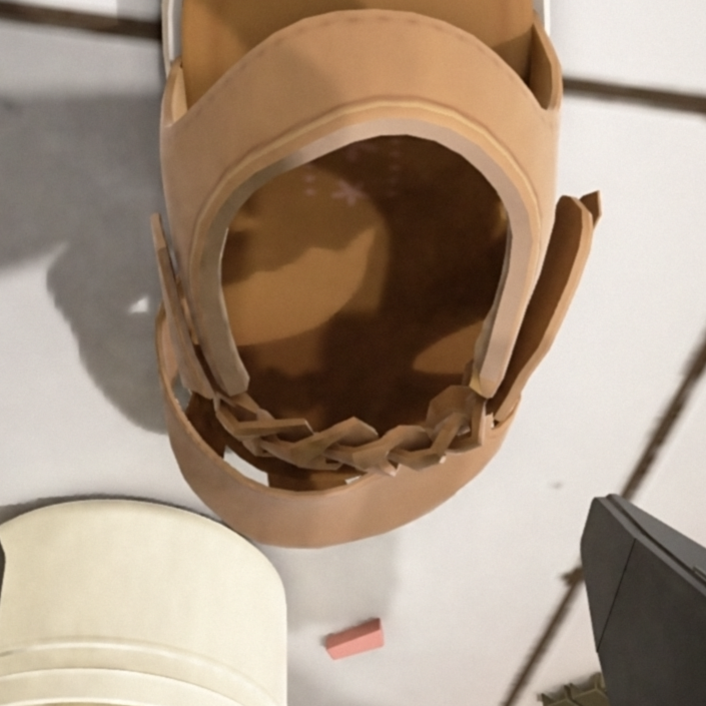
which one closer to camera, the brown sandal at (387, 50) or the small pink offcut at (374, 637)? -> brown sandal
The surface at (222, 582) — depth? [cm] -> 29.0
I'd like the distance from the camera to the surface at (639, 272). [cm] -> 24.6
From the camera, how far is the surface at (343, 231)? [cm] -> 21.6
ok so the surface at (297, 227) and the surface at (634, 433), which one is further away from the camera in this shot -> surface at (634, 433)
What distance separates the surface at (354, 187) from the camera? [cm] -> 20.7
